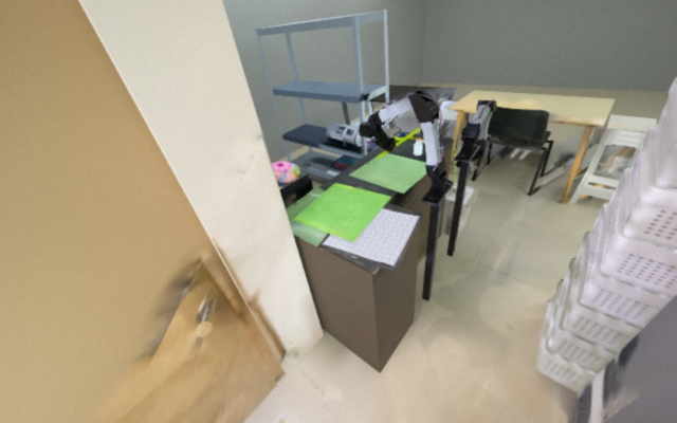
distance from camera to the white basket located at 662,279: 32.8 inches
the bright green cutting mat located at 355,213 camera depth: 49.4 inches
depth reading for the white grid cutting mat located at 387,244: 42.0 inches
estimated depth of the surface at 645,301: 34.9 inches
